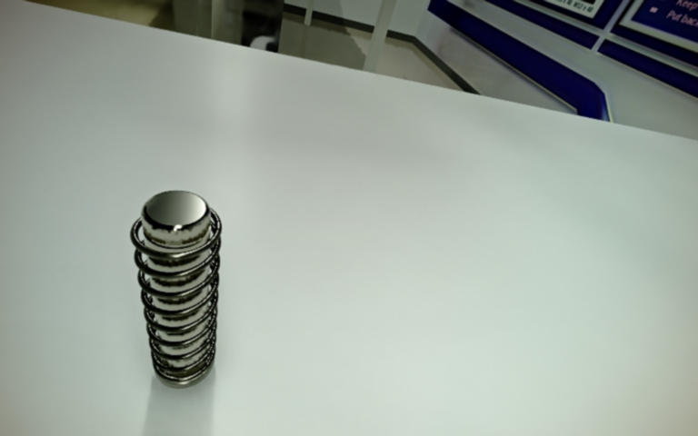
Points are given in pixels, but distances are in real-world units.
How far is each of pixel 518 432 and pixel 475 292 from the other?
0.056 meters

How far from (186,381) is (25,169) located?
11.6 cm

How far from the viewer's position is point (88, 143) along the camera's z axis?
0.162 metres

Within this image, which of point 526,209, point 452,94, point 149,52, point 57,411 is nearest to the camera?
point 57,411

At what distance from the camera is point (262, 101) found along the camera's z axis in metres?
0.243

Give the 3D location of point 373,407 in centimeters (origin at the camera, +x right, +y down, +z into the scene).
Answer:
(0.7, 5.7, 10.6)

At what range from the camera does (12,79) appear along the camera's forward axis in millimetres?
184

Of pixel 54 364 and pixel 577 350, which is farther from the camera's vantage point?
pixel 577 350

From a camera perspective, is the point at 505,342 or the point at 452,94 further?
the point at 452,94

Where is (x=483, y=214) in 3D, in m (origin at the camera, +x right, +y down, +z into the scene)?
(0.078, -0.002, 0.206)

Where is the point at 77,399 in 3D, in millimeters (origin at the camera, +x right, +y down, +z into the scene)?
(-68, 45, 88)

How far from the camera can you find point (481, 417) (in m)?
0.112

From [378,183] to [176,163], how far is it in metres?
0.105

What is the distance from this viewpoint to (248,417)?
9.5 cm

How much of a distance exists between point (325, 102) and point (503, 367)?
0.215 metres

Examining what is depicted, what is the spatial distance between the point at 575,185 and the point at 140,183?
0.967 ft

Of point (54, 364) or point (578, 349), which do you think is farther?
point (578, 349)

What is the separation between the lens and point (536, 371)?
132 mm

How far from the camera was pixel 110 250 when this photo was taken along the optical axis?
12.3cm

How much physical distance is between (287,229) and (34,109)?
13.9cm

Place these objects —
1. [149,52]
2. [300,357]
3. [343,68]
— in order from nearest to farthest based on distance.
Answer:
[300,357] → [149,52] → [343,68]

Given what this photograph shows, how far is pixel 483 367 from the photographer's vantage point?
127 millimetres

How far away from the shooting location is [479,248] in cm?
18.0
